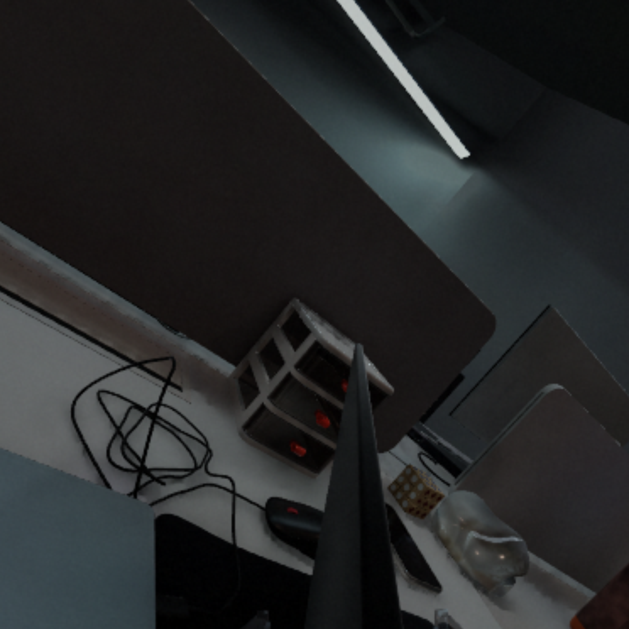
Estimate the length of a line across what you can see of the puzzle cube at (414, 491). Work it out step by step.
Real size ≈ 8.0 cm
Opposite edges: (398, 475), (432, 509)
Apparent size = √((432 - 398)² + (509 - 475)²) = 48 px
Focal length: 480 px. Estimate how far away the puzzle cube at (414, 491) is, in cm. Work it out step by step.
Distance = focal length × real size / apparent size = 480 × 8.0 / 48 = 80.0 cm
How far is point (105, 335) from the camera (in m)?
0.551
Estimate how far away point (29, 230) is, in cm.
56.7
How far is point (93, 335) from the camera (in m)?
0.530
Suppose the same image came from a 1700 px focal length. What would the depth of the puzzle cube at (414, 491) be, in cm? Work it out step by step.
Distance = focal length × real size / apparent size = 1700 × 8.0 / 48 = 283.3 cm
